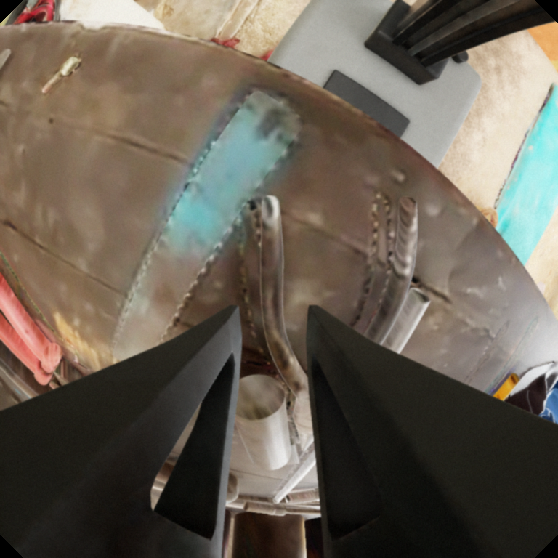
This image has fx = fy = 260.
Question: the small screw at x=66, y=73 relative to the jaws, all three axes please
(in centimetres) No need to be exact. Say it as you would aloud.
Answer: left by seven centimetres, then up by nine centimetres, then forward by one centimetre

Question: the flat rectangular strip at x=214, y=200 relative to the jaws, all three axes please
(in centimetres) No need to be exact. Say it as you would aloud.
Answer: left by two centimetres, then up by four centimetres, then forward by one centimetre

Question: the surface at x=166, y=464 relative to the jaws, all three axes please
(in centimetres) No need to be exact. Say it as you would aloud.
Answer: left by nine centimetres, then down by fifteen centimetres, then forward by one centimetre

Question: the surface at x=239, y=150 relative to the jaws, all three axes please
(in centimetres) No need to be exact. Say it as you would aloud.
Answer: left by one centimetre, then up by five centimetres, then forward by one centimetre

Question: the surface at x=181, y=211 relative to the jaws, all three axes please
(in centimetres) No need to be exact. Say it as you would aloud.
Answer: left by three centimetres, then up by three centimetres, then forward by one centimetre

